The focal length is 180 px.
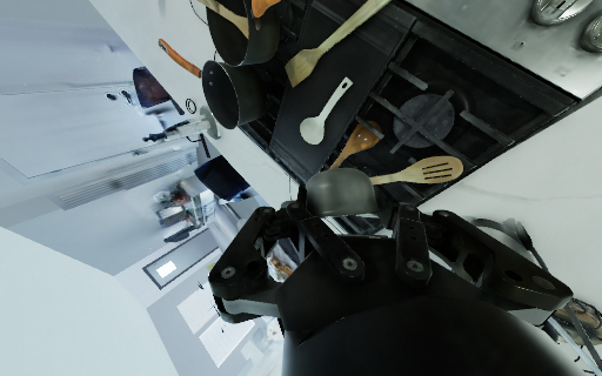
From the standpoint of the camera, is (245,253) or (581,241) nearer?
(245,253)

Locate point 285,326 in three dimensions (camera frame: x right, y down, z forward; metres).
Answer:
(-0.006, 0.048, 0.062)

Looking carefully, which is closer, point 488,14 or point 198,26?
point 488,14

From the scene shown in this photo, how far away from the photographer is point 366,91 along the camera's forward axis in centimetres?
40.8

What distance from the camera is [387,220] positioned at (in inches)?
5.34

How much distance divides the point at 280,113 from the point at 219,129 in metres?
0.497

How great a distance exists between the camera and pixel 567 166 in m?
0.294

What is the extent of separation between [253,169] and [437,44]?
0.806 meters

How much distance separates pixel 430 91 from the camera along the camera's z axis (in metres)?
0.374

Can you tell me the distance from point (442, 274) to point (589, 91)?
0.419m

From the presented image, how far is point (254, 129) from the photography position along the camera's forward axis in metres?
0.735

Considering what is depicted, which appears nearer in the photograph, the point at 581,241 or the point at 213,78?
the point at 581,241

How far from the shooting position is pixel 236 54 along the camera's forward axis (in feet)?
1.701

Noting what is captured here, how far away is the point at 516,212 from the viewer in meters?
0.359

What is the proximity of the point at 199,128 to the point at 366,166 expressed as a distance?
0.852m

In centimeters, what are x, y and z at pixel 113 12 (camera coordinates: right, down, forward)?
(-119.1, -111.6, 113.4)

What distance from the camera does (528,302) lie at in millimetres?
69
